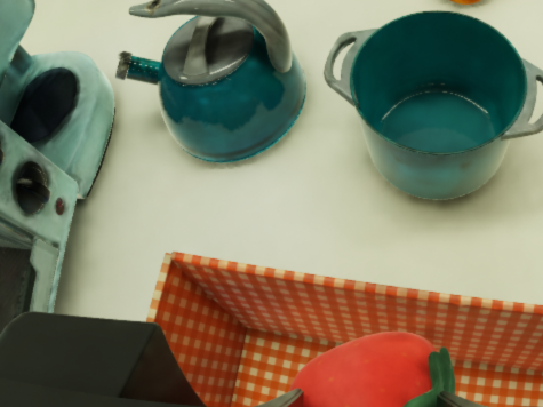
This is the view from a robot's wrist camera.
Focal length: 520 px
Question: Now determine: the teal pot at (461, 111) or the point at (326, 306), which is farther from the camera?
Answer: the teal pot at (461, 111)

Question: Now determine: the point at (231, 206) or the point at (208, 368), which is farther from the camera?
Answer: the point at (231, 206)

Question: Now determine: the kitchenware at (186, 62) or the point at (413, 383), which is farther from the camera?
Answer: the kitchenware at (186, 62)

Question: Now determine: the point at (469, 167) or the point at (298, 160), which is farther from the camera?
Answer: the point at (298, 160)

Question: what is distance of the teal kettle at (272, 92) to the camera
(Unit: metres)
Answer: roughly 0.382 m

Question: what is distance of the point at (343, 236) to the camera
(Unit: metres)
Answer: roughly 0.371 m

